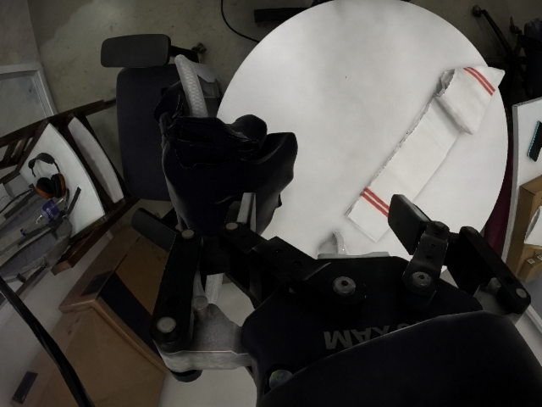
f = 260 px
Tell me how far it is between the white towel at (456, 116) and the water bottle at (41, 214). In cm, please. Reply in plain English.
The distance of the white towel at (456, 116) from the water bottle at (41, 214) is about 138.0 cm.
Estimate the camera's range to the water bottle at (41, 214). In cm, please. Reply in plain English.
The distance from the camera to the water bottle at (41, 214) comes out to 73.9 cm.
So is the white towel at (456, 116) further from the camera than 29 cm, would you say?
Yes.
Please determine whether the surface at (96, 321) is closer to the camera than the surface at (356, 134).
No.
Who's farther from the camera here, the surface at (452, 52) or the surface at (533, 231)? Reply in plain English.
Comparing the surface at (533, 231) and the surface at (452, 52), the more distant object is the surface at (533, 231).
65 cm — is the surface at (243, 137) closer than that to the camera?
Yes.
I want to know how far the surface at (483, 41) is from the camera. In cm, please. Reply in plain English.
The surface at (483, 41) appears at a camera distance of 100.9 cm.
